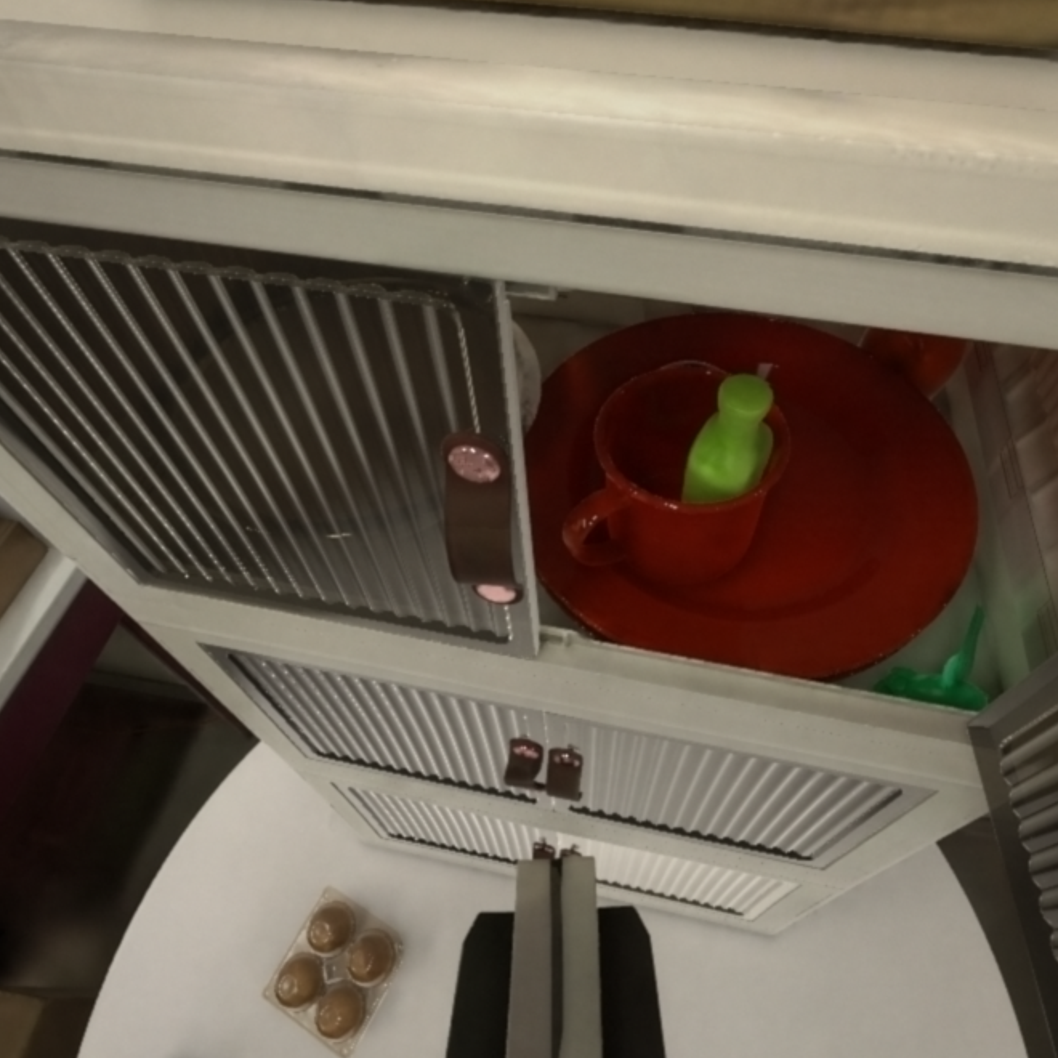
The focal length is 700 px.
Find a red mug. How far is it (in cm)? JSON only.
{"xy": [656, 444], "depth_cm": 39.4}
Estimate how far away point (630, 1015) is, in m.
0.08
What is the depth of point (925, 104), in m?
0.13
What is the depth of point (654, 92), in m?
0.13
